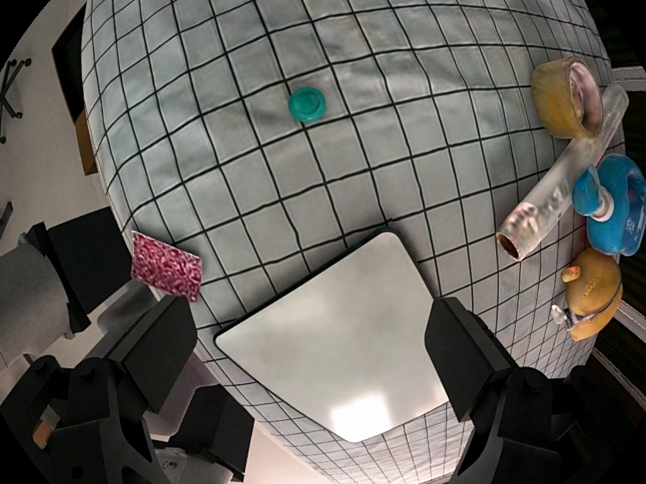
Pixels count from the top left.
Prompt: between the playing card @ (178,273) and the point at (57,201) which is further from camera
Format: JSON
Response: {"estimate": "point at (57,201)"}

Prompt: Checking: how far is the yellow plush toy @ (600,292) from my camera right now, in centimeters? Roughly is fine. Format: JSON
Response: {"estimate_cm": 17}

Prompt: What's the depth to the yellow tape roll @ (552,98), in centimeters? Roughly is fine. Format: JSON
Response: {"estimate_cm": 14}

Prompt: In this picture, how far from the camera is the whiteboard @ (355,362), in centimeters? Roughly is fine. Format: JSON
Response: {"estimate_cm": 25}

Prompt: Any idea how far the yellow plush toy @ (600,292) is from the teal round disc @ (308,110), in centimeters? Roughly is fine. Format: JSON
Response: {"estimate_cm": 39}

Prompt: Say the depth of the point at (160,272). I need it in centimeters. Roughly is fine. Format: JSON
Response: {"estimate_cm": 22}

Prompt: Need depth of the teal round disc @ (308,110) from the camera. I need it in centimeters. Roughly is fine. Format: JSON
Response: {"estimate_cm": 17}

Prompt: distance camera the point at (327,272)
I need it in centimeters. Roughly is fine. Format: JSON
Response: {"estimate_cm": 22}

